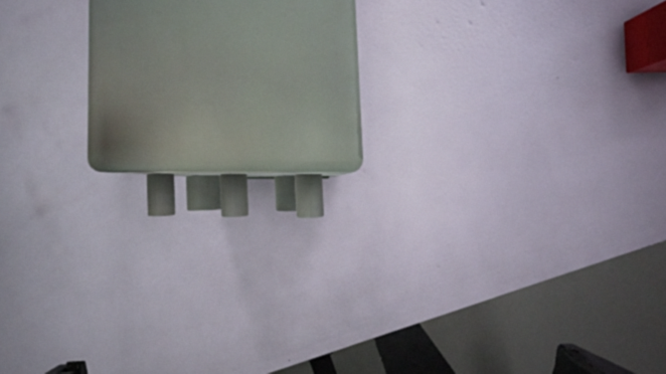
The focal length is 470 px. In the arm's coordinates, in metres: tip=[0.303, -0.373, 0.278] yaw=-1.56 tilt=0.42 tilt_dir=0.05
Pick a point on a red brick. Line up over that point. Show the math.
Red brick: at (637, 49)
Going straight down, the gripper lands at: (317, 247)
Error right in the image ≈ 0.189 m
Error up in the image ≈ 0.107 m
Image right, in the arm's axes = (cos(yaw), sin(yaw)) = (cos(-1.56), sin(-1.56)) = (0.011, -1.000)
Image up, in the arm's axes = (-sin(yaw), cos(yaw)) = (1.000, 0.011)
Move = error right · image right + error up · image up = 0.189 · (0.011, -1.000) + 0.107 · (1.000, 0.011) = (0.109, -0.188) m
Target = tip + move = (0.303, -0.373) + (0.109, -0.188) = (0.412, -0.561) m
Length of the move = √(0.109² + (-0.188)²) = 0.217 m
Lined up already (within 0.02 m)? 0.217 ≥ 0.02, so no
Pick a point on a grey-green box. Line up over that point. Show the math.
Grey-green box: at (195, 88)
Going straight down, the gripper lands at: (317, 247)
Error right in the image ≈ -0.031 m
Error up in the image ≈ 0.068 m
Image right, in the arm's axes = (cos(yaw), sin(yaw)) = (cos(-1.56), sin(-1.56)) = (0.011, -1.000)
Image up, in the arm's axes = (-sin(yaw), cos(yaw)) = (1.000, 0.011)
Move = error right · image right + error up · image up = -0.031 · (0.011, -1.000) + 0.068 · (1.000, 0.011) = (0.068, 0.032) m
Target = tip + move = (0.303, -0.373) + (0.068, 0.032) = (0.371, -0.341) m
Length of the move = √(0.068² + 0.032²) = 0.075 m
Lined up already (within 0.02 m)? 0.075 ≥ 0.02, so no
